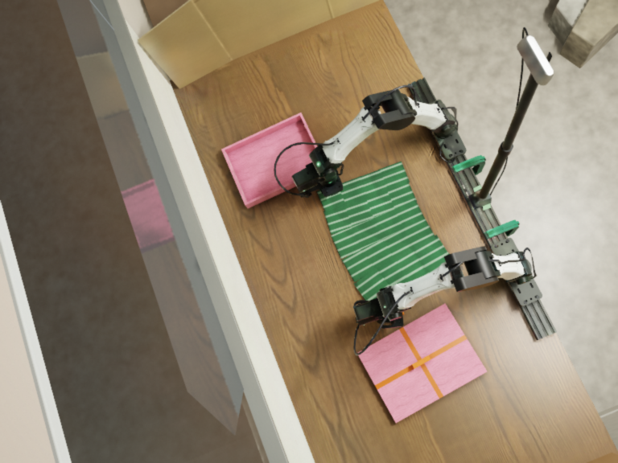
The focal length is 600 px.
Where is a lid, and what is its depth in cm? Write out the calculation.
Position in the image: (400, 380)
Endpoints: (376, 388), (465, 337)
Size in the image = √((465 - 376)² + (388 - 337)²) = 103 px
Actual size ≈ 30.5 cm
Distance from the camera = focal length × actual size / size in the image = 600 × 30.5 / 103 = 177.7 cm
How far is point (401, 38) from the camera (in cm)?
204.5
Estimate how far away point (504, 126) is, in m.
2.690
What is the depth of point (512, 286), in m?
1.760
